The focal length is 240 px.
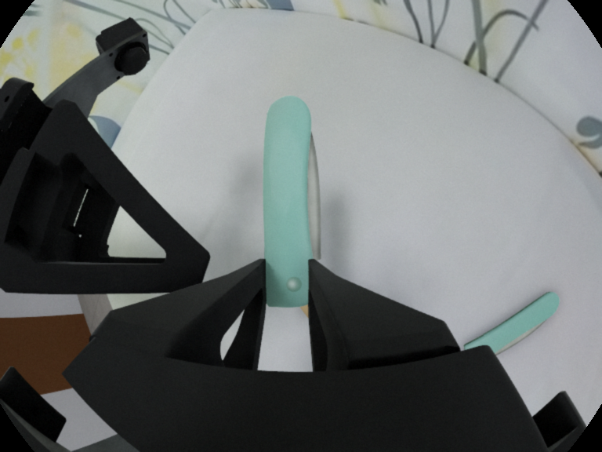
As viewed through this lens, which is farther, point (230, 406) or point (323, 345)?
point (323, 345)

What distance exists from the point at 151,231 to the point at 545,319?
0.270 metres

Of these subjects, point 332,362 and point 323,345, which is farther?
point 323,345

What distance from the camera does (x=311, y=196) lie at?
107mm

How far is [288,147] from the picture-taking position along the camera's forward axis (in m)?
0.104

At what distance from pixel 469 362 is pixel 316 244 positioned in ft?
0.276

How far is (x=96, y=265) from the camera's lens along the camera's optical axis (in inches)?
2.21

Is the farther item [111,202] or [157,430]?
[111,202]

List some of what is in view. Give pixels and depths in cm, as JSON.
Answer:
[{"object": "green folding knife", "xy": [288, 267], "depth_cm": 10.2}]

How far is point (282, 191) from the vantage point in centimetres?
10.3

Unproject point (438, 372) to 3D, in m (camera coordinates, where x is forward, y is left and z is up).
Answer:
(0.025, -0.019, -0.020)

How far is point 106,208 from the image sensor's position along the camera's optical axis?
3.90 inches

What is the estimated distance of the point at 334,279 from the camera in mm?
67

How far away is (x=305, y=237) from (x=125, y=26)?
0.154m

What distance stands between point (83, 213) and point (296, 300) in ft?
0.404

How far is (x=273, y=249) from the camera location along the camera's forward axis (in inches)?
4.03

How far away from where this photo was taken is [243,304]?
67mm

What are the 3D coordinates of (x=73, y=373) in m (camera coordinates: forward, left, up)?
(0.020, 0.035, -0.023)
